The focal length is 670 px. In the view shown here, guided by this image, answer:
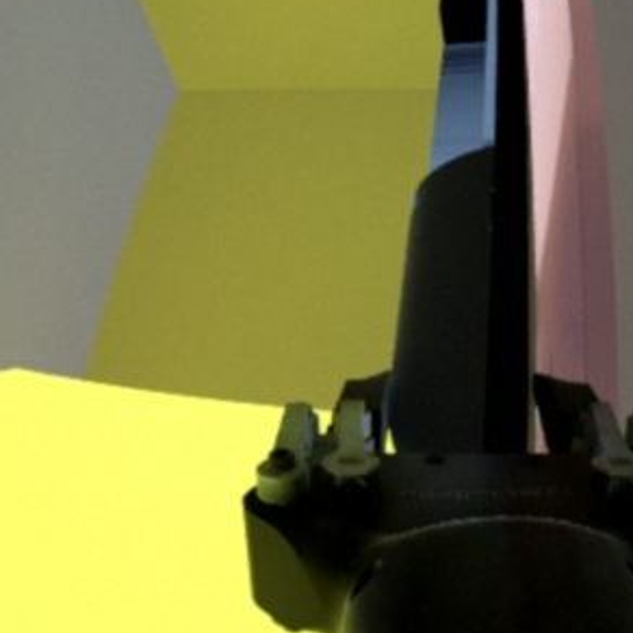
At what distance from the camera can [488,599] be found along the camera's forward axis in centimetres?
7.4

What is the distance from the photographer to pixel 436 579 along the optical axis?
0.083 m

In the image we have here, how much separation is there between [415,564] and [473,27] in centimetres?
31.1

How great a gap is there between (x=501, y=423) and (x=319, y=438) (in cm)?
4.7

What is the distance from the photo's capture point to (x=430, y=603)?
3.07 inches

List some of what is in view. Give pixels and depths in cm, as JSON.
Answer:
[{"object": "black monitor", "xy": [486, 139], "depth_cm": 22.2}]

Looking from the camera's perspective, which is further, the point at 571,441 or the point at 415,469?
the point at 571,441

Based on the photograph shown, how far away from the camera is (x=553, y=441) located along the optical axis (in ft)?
0.603

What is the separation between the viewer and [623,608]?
7.4cm

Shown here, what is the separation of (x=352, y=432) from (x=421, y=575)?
59 millimetres

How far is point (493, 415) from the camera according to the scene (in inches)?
6.81

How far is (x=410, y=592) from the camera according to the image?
3.26 inches

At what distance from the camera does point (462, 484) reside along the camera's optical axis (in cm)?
13.0

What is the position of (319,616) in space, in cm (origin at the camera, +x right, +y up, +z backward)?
(-0.1, -5.3, -11.2)

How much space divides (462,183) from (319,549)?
146mm

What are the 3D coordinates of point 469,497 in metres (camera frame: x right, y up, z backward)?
(0.028, -0.036, -0.125)

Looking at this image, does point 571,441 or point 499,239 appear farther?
point 499,239

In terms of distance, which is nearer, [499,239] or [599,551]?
[599,551]
